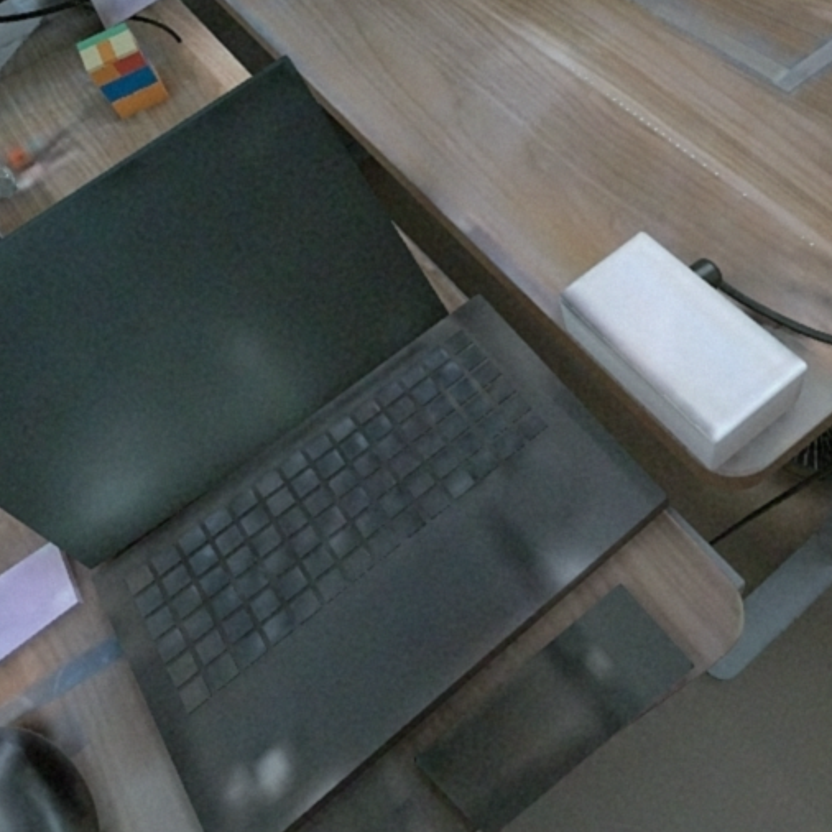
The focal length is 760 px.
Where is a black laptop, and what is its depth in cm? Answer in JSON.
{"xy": [346, 390], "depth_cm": 54.8}
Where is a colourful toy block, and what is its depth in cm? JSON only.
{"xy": [124, 69], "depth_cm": 74.9}
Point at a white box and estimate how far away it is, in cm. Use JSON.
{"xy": [645, 316], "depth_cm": 45.5}
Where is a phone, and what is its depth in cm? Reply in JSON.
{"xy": [615, 651], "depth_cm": 43.7}
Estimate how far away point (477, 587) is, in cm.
46.1
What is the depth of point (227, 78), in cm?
78.6
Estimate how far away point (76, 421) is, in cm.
48.8
